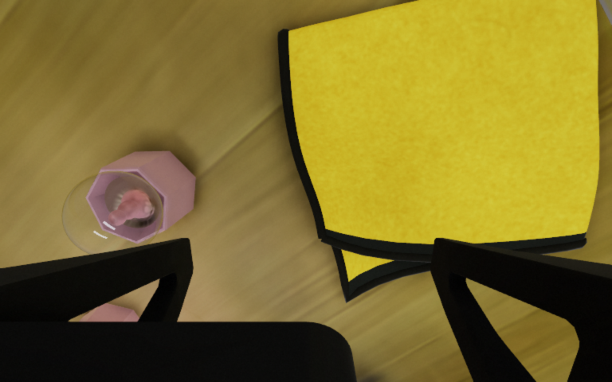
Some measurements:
depth at the pink snow globe located at <121, 197>:
146 millimeters
the pink snow globe located at <121, 197> → point <446, 243> length:
137 millimeters
farther-by point <488, 200> vs point <149, 318>:
84 millimeters
depth to point <446, 243>:
107 millimeters
depth at point <496, 141>:
170 millimeters
point <114, 333> distance to camera:
37 millimeters
